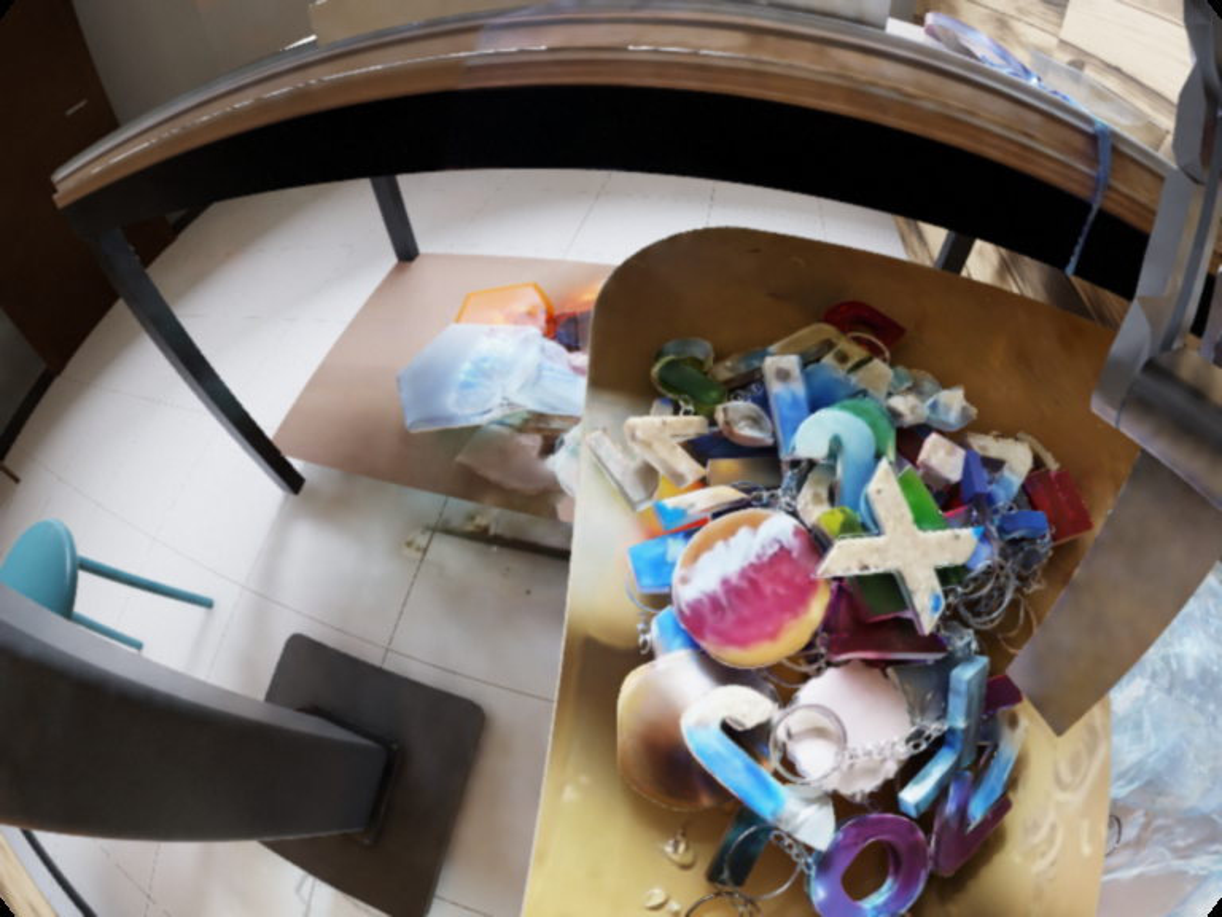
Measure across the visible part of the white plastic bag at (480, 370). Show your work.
Physical size ~ 31.7 cm
Endpoints: (398, 389), (566, 351)
Size in pixels = sqrt((566 - 398)**2 + (389 - 351)**2) = 172 px
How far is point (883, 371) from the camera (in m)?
0.196
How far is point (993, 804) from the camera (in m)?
0.117
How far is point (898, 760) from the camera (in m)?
0.127
